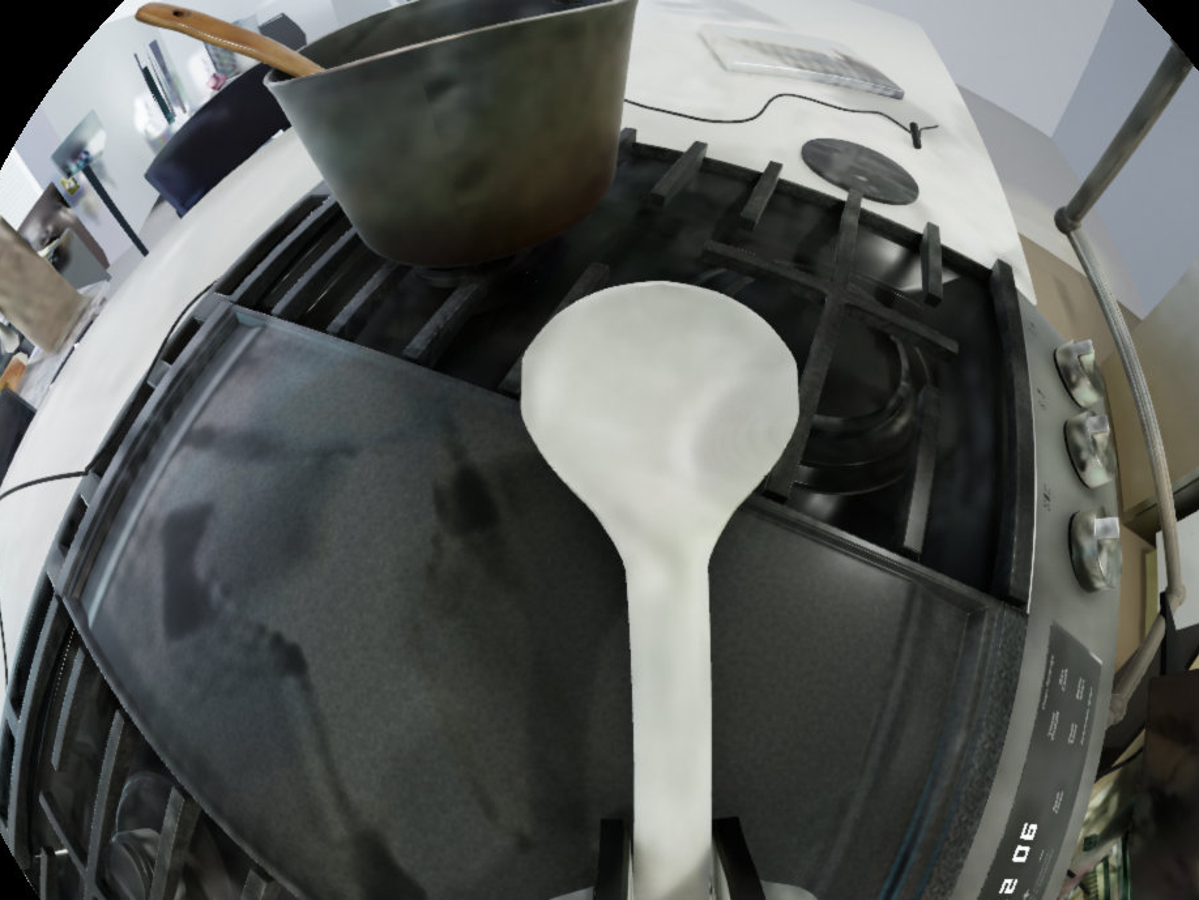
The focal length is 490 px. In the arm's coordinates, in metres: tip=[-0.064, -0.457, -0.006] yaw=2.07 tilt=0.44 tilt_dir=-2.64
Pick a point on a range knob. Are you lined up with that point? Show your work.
Range knob: pixel (1099, 470)
Going straight down, the gripper lands at: (660, 813)
Gap right in the image ≈ 0.280 m
Gap up in the image ≈ 0.139 m
Image right, in the arm's axes = (cos(yaw), sin(yaw)) = (cos(2.07), sin(2.07)) = (-0.479, 0.878)
Image up, in the arm's axes = (-sin(yaw), cos(yaw)) = (-0.878, -0.479)
Move = gap right * image right + gap up * image up = 0.280 * (-0.479, 0.878) + 0.139 * (-0.878, -0.479) = (-0.256, 0.179) m
Goal = tip + move = (-0.064, -0.457) + (-0.256, 0.179) = (-0.320, -0.278) m
Distance to move = sqrt((-0.256)^2 + 0.179^2) = 0.312 m
Lined up (within 0.02 m)? 0.312 >= 0.02, so no
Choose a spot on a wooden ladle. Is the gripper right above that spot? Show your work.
Wooden ladle: pixel (299, 64)
Going straight down, the gripper lands at: (660, 813)
Gap right in the image ≈ -0.175 m
Gap up in the image ≈ 0.294 m
Image right, in the arm's axes = (cos(yaw), sin(yaw)) = (cos(2.07), sin(2.07)) = (-0.479, 0.878)
Image up, in the arm's axes = (-sin(yaw), cos(yaw)) = (-0.878, -0.479)
Move = gap right * image right + gap up * image up = -0.175 * (-0.479, 0.878) + 0.294 * (-0.878, -0.479) = (-0.174, -0.294) m
Goal = tip + move = (-0.064, -0.457) + (-0.174, -0.294) = (-0.238, -0.751) m
Distance to move = sqrt((-0.174)^2 + (-0.294)^2) = 0.342 m
Lined up (within 0.02 m)? 0.342 >= 0.02, so no
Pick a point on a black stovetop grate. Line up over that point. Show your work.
Black stovetop grate: pixel (122, 728)
Going straight down, the gripper lands at: (660, 813)
Gap right in the image ≈ -0.263 m
Gap up in the image ≈ -0.012 m, after correcting for the viewing angle (in raw pixels, the point is above the landing spot)
Image right, in the arm's axes = (cos(yaw), sin(yaw)) = (cos(2.07), sin(2.07)) = (-0.479, 0.878)
Image up, in the arm's axes = (-sin(yaw), cos(yaw)) = (-0.878, -0.479)
Move = gap right * image right + gap up * image up = -0.263 * (-0.479, 0.878) + (-0.012) * (-0.878, -0.479) = (0.137, -0.225) m
Goal = tip + move = (-0.064, -0.457) + (0.137, -0.225) = (0.073, -0.682) m
Distance to move = sqrt(0.137^2 + (-0.225)^2) = 0.263 m
Lined up to begin with (within 0.02 m)? 0.263 >= 0.02, so no
